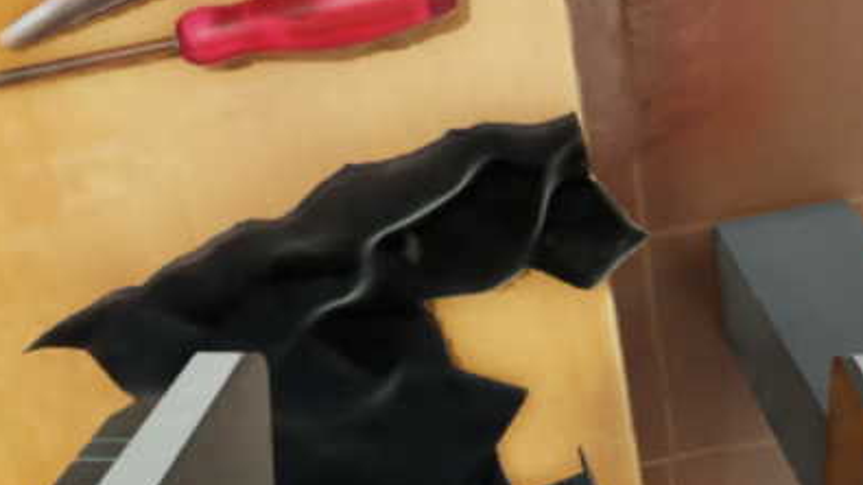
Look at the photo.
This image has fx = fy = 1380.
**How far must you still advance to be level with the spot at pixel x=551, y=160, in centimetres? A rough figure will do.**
36 cm

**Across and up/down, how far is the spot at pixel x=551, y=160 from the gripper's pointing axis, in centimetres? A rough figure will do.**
left: 1 cm, down: 6 cm

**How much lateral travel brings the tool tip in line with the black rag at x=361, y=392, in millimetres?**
left: 79 mm

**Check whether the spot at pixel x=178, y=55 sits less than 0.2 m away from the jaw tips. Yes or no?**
no

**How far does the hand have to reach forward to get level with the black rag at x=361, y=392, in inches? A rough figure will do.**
14 in

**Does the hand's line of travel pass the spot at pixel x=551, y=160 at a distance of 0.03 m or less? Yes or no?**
no

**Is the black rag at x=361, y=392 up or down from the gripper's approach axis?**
down

